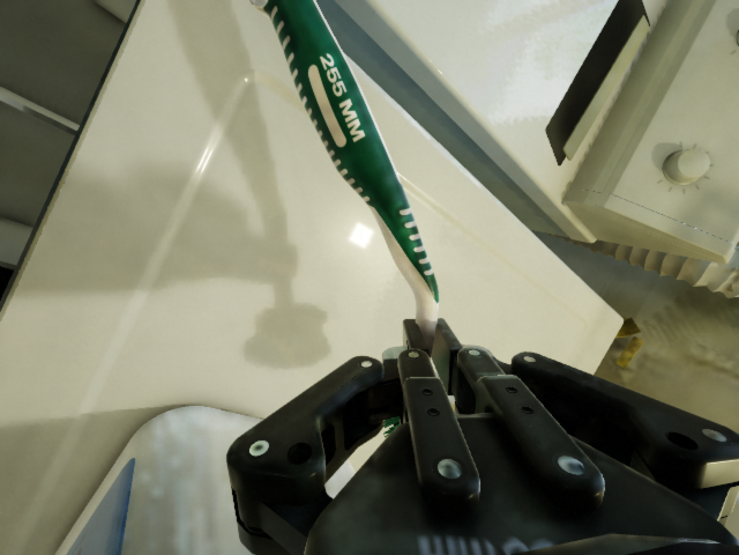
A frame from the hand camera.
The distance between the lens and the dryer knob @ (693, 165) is 400 mm.
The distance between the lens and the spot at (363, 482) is 72 mm.
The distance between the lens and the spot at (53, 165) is 230 mm.
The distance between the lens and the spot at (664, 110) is 422 mm.
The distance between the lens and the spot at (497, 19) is 329 mm.
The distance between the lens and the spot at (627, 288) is 764 mm.
